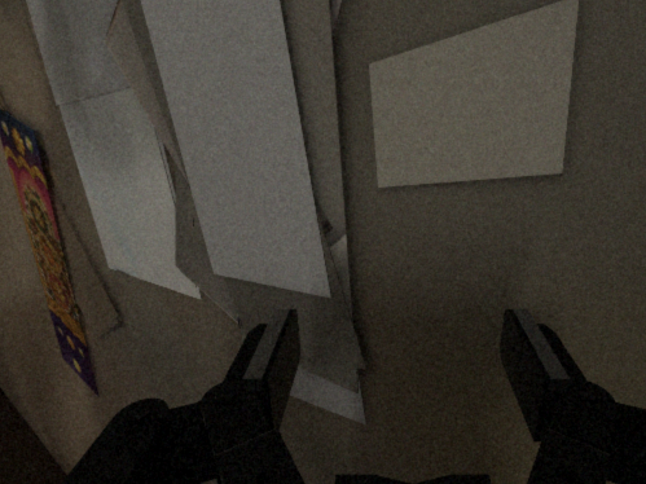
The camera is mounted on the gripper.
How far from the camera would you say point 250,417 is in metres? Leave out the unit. 0.100
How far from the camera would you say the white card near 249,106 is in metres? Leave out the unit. 0.273
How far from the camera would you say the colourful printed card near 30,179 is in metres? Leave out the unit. 0.636
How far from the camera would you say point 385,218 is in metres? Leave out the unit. 0.246
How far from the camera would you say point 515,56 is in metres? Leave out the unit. 0.166
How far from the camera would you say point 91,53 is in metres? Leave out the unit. 0.413
